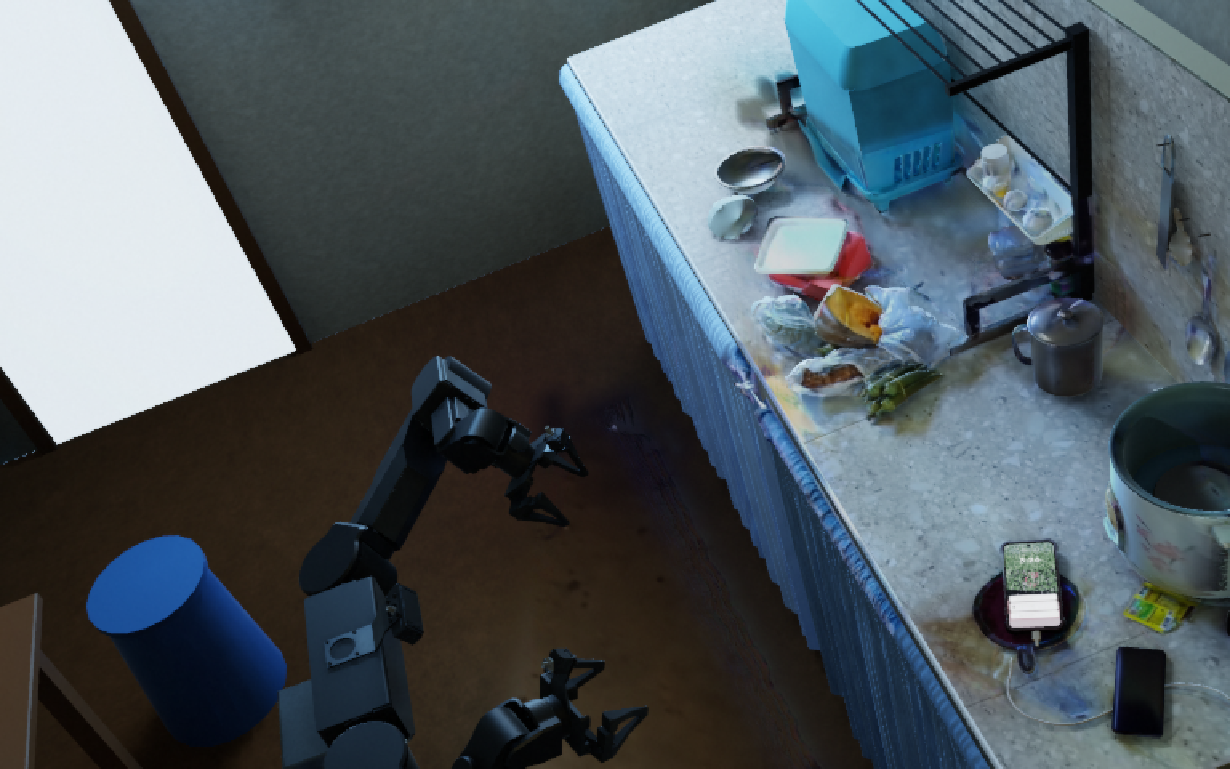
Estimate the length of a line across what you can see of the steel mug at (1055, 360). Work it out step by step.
Real size ≈ 14.3 cm
Opposite edges: (1017, 358), (1103, 364)
Size in pixels = √((1103 - 1017)² + (364 - 358)²) = 86 px
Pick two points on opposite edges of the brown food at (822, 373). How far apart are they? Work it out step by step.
Real size ≈ 15.4 cm
Opposite edges: (788, 375), (875, 371)
Size in pixels = √((875 - 788)² + (375 - 371)²) = 87 px
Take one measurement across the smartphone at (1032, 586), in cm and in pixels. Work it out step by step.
Real size ≈ 8.0 cm
Opposite edges: (1004, 589), (1060, 585)
Size in pixels = √((1060 - 1004)² + (589 - 585)²) = 56 px
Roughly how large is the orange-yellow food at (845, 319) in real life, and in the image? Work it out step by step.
Real size ≈ 12.3 cm
Opposite edges: (820, 305), (880, 339)
Size in pixels = √((880 - 820)² + (339 - 305)²) = 69 px
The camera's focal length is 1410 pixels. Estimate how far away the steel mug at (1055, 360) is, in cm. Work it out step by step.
Depth = focal length · real size / size in pixels = 1410 · 14.3 / 86 = 234.5 cm
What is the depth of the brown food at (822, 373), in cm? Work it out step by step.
Depth = focal length · real size / size in pixels = 1410 · 15.4 / 87 = 249.6 cm
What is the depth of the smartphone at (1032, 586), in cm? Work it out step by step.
Depth = focal length · real size / size in pixels = 1410 · 8.0 / 56 = 201.4 cm
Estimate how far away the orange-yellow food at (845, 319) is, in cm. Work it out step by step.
Depth = focal length · real size / size in pixels = 1410 · 12.3 / 69 = 251.3 cm
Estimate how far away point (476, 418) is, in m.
2.119
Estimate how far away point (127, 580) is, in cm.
339.8
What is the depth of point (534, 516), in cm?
214.0
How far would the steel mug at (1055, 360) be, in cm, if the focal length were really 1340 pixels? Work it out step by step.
Depth = focal length · real size / size in pixels = 1340 · 14.3 / 86 = 222.8 cm
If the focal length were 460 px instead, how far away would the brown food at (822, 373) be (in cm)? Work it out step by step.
Depth = focal length · real size / size in pixels = 460 · 15.4 / 87 = 81.4 cm
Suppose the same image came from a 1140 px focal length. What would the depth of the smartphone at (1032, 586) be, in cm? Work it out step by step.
Depth = focal length · real size / size in pixels = 1140 · 8.0 / 56 = 162.9 cm
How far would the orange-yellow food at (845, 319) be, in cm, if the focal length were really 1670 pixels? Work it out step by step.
Depth = focal length · real size / size in pixels = 1670 · 12.3 / 69 = 297.7 cm
